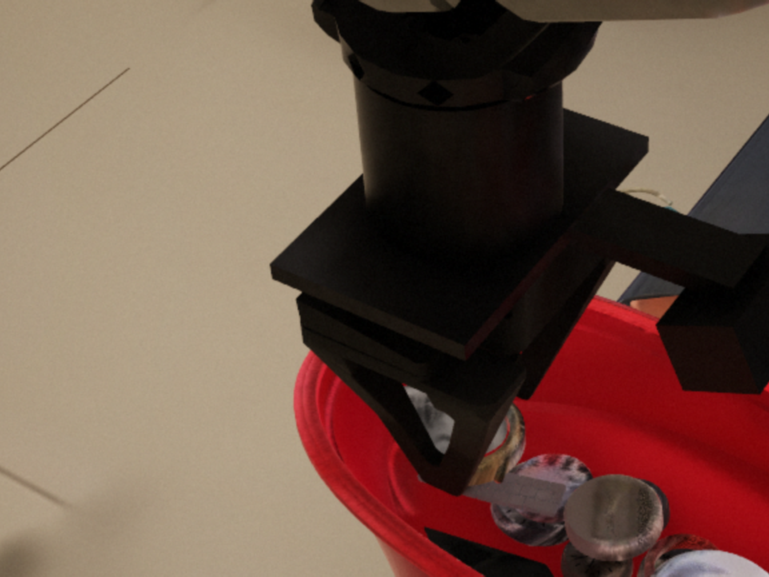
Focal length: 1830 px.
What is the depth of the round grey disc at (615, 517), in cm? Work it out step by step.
Real span ≈ 3.2 cm
Edges: (563, 517), (663, 517)
Span in pixels = 663 - 563 = 100 px
Depth = focal length × real span / span in pixels = 1830 × 3.2 / 100 = 58.6 cm
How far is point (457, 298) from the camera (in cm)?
50.0
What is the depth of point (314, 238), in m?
0.52
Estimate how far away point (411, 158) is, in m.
0.49
